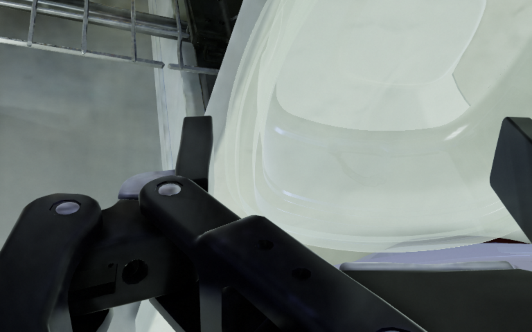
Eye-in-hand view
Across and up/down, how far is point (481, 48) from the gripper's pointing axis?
right 0.085 m / down 0.012 m
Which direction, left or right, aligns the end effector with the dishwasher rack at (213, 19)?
left
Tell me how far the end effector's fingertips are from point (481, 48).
roughly 0.147 m
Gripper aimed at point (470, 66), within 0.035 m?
no
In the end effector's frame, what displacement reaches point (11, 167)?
left 0.236 m / down 0.179 m / forward 0.325 m
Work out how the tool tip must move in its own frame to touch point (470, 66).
right 0.082 m / down 0.022 m / forward 0.122 m
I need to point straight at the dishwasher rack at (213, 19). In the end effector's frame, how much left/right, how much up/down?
left 0.053 m / down 0.068 m
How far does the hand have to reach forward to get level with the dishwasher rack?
roughly 0.402 m
